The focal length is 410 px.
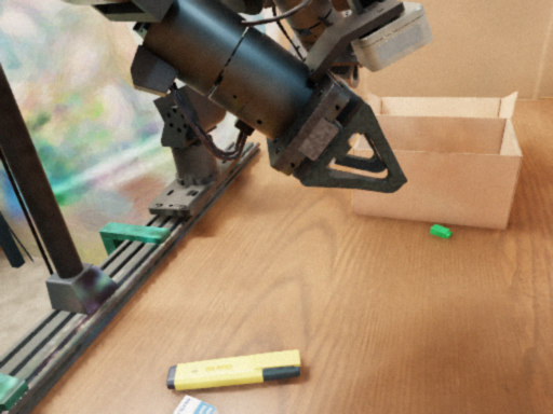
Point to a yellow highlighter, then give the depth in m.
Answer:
(237, 374), 0.345 m

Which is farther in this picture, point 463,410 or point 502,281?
point 502,281

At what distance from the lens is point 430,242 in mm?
501

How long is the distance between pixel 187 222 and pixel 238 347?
22.5 centimetres

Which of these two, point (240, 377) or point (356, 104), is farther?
point (240, 377)

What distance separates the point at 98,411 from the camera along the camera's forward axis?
342 mm

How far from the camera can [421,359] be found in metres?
0.356

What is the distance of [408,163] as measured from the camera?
1.669 ft

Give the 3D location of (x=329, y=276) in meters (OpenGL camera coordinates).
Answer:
(0.061, -0.079, -0.463)

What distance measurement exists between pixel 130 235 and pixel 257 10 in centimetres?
35.0

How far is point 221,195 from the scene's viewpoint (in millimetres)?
660

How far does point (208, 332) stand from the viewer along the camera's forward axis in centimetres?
40.7

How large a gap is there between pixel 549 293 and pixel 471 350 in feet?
0.394

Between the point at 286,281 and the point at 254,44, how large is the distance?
281 millimetres

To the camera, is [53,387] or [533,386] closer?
[533,386]

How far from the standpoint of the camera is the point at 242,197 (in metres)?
0.647

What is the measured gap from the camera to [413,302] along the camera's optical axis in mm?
416

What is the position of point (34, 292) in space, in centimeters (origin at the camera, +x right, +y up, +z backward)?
(-99.7, -35.3, -167.7)
